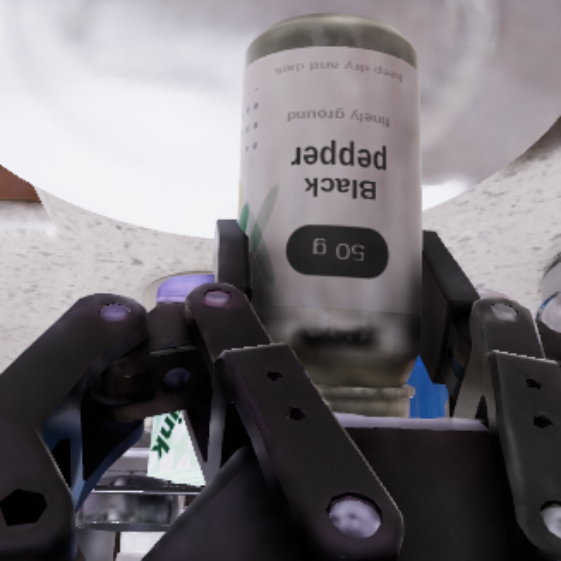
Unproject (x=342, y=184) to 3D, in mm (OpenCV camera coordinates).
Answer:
(13, -21, 147)

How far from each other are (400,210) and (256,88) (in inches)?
1.79

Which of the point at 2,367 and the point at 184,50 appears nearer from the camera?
the point at 184,50

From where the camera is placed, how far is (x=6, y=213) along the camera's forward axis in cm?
36.2

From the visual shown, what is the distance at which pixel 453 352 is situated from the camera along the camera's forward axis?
141mm

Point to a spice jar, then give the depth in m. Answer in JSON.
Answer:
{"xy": [318, 91], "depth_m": 0.150}

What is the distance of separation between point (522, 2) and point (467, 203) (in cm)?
14.5

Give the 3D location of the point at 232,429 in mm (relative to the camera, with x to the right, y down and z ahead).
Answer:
(-8, 23, 108)

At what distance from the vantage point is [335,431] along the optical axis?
91 mm

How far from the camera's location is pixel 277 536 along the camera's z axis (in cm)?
8.4

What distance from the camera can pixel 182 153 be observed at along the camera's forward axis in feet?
0.926

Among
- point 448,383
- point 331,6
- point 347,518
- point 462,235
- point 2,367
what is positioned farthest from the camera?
point 2,367

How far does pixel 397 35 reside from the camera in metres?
0.158

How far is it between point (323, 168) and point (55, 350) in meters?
0.070

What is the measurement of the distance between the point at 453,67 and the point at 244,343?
0.524 feet

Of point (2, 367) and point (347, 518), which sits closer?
point (347, 518)

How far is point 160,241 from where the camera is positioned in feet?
1.208

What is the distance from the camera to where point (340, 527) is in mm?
77
